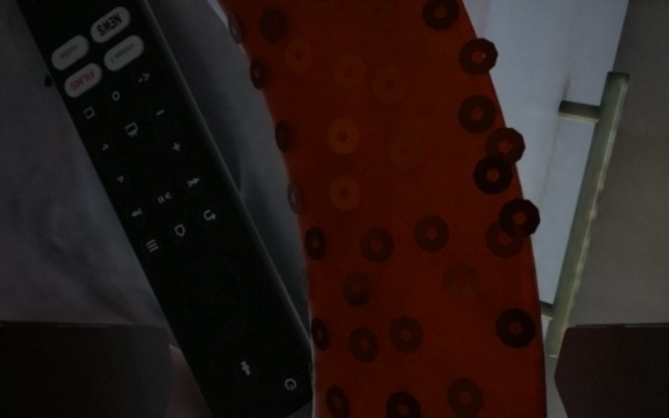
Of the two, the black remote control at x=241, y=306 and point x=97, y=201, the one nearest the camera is the black remote control at x=241, y=306.
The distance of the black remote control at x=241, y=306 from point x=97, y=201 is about 0.08 m.
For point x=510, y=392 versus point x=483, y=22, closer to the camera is point x=510, y=392.
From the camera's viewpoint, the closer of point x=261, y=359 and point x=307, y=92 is point x=307, y=92.
